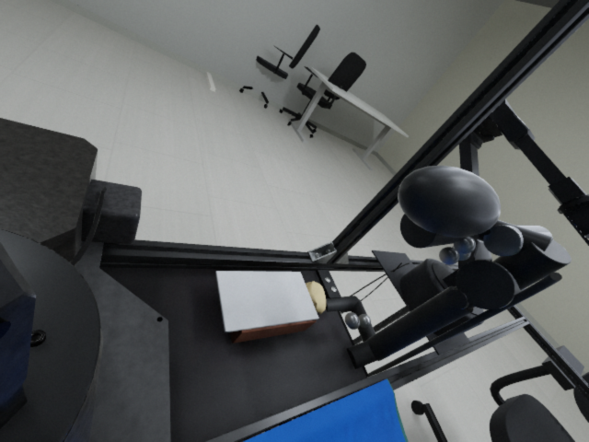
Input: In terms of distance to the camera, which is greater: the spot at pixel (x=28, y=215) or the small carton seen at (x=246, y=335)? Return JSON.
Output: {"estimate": "small carton seen at (x=246, y=335)"}
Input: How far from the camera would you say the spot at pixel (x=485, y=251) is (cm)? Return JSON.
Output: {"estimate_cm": 37.7}
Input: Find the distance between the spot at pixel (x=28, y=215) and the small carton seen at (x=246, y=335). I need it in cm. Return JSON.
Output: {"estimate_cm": 18.1}
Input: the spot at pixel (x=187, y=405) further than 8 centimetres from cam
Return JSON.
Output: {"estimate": true}
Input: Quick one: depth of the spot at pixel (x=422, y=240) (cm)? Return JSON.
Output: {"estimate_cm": 19.7}
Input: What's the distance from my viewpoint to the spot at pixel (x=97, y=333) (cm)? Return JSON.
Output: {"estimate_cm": 9.9}
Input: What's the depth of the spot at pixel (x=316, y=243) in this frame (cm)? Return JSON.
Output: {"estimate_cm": 174.5}
